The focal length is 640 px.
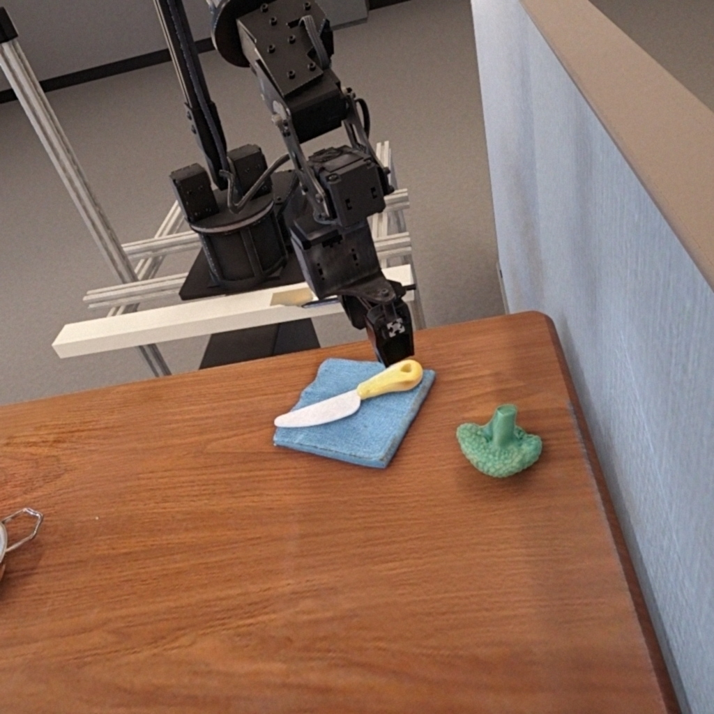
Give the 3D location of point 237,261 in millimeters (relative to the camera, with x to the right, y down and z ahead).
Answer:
(-128, -102, 679)

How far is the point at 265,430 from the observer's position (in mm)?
526

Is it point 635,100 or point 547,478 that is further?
point 547,478

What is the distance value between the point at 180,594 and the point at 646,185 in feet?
1.189

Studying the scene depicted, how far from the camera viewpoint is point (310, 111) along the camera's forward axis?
348 mm

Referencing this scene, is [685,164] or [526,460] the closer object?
[685,164]

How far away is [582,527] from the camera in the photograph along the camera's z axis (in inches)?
15.31

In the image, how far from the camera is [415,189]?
7.494ft

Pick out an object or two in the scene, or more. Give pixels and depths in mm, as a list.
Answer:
- toy knife (380, 383): 511 mm
- blue cloth (360, 436): 483 mm
- green broccoli (502, 452): 411 mm

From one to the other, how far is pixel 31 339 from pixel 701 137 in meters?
2.155

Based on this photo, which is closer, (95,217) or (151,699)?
(151,699)

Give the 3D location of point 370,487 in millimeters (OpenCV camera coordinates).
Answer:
(10, 93, 453)

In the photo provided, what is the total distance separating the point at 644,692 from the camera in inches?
12.25

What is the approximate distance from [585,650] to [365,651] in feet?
0.388

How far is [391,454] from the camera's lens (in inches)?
18.31

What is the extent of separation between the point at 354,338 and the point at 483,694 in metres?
1.346

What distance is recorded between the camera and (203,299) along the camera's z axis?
2.005 m

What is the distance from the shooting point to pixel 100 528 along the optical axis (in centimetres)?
48.1
